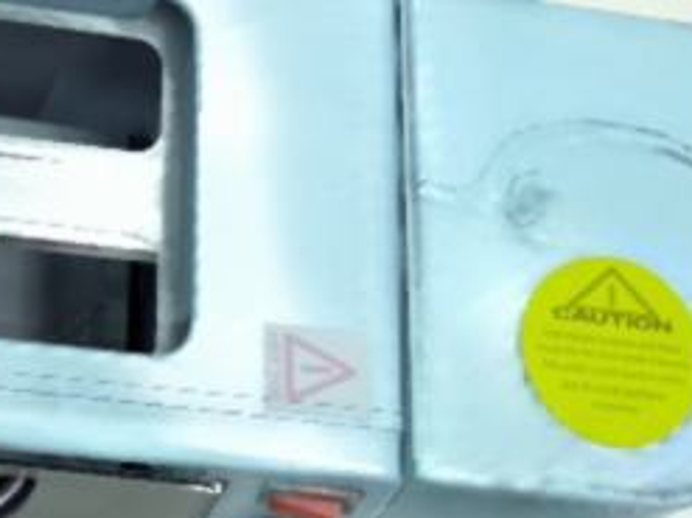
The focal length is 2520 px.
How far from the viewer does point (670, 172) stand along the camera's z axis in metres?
0.835

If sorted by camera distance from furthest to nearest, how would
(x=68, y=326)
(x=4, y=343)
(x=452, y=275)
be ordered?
1. (x=68, y=326)
2. (x=452, y=275)
3. (x=4, y=343)

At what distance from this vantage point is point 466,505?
2.606 ft

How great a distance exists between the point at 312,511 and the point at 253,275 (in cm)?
7.5

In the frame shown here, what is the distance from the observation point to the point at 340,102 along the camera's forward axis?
814mm

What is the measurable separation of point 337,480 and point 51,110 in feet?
0.692

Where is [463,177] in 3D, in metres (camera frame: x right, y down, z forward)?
(0.038, -0.026, 0.810)

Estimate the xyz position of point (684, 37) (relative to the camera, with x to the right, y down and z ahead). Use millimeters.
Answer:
(115, -75, 860)

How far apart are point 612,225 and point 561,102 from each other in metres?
0.046

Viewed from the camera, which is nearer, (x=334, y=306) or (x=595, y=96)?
(x=334, y=306)

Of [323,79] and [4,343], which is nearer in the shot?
[4,343]

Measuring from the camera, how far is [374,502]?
781 mm

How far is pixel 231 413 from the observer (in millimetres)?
757

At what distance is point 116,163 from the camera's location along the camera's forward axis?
0.805 metres

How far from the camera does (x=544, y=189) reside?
817 millimetres

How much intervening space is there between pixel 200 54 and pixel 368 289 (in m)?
0.094

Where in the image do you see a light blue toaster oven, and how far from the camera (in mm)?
(362,399), 769 mm

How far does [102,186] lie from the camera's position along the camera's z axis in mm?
801
